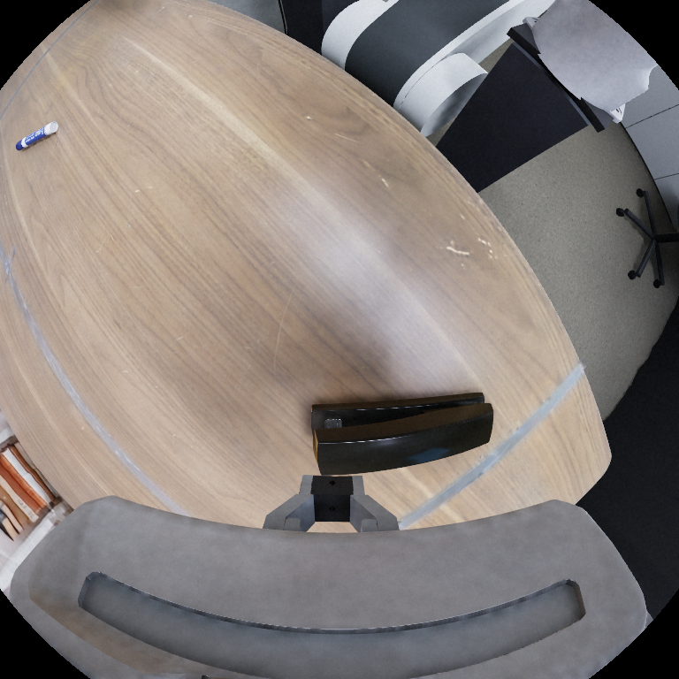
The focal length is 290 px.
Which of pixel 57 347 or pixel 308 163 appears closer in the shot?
pixel 308 163

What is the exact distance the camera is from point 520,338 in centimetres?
23.5

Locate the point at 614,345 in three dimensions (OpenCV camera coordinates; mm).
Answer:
(1562, 33, 1127)

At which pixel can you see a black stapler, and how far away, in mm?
[362,446], 189 mm

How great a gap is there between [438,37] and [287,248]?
0.51 m

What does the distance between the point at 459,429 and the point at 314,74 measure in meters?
0.34

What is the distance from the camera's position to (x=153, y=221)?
0.22 m

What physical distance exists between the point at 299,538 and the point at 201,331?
203 millimetres

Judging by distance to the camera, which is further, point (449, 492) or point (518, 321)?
point (449, 492)

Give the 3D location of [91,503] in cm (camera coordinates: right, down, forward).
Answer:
(-9.7, 6.4, 7.0)

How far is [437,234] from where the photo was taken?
0.22 metres

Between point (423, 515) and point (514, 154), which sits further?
point (514, 154)

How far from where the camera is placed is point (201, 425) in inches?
9.85

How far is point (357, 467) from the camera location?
0.629 feet

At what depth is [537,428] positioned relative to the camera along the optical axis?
0.828 feet

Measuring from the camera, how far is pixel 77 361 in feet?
0.79

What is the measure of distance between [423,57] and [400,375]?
0.54m

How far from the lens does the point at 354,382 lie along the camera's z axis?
242 millimetres
